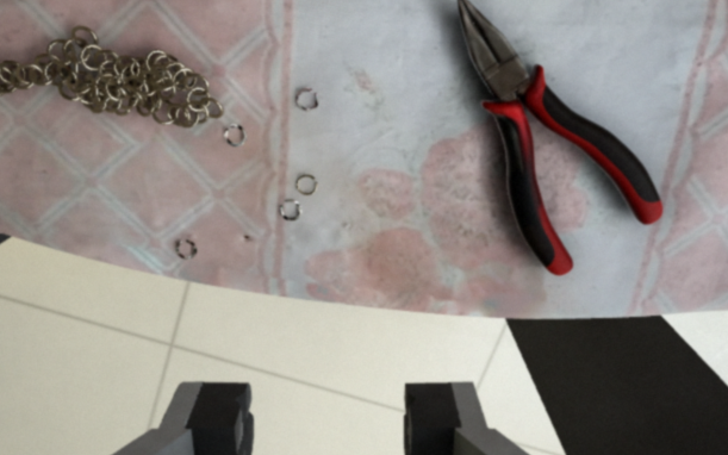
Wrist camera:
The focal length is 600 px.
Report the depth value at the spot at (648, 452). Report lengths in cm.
Around 46.9 centimeters.
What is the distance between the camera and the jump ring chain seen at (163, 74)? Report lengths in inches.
Around 8.8 inches.
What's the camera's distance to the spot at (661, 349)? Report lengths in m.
Around 0.534 meters.
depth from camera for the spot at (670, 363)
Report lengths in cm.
Around 51.6 centimeters.
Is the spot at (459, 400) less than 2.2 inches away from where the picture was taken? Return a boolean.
False
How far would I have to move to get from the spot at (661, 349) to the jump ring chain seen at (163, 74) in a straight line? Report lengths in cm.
Around 48.9 centimeters.
